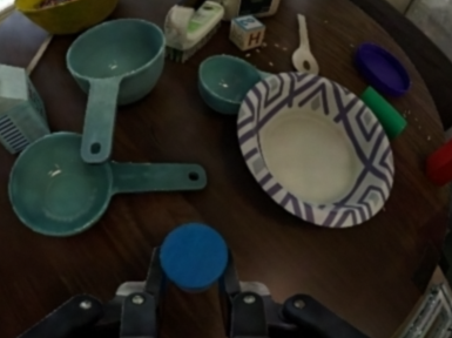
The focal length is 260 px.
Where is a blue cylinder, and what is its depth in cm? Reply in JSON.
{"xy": [198, 259], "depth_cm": 10.5}
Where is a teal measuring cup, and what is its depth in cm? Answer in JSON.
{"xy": [117, 61], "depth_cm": 26.5}
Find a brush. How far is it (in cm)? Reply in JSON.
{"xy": [186, 26], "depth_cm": 23.5}
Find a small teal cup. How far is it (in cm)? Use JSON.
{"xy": [224, 83], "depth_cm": 25.5}
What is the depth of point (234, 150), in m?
0.228
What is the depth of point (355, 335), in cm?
6.1
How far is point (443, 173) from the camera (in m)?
0.196
